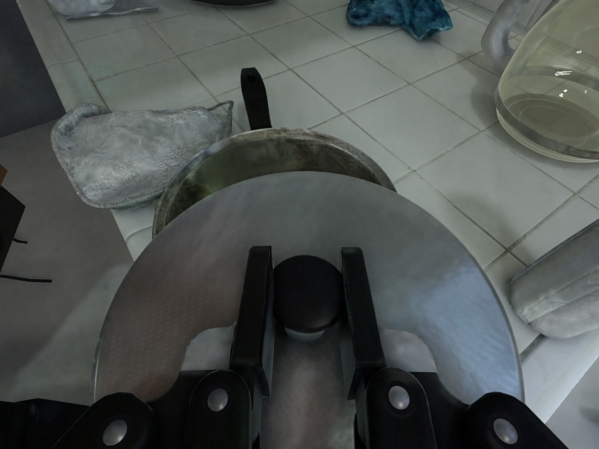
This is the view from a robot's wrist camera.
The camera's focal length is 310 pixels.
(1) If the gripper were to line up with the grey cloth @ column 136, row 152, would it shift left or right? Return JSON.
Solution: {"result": "left"}
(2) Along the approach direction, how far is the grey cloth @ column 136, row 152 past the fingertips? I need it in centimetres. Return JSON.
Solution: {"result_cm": 19.9}
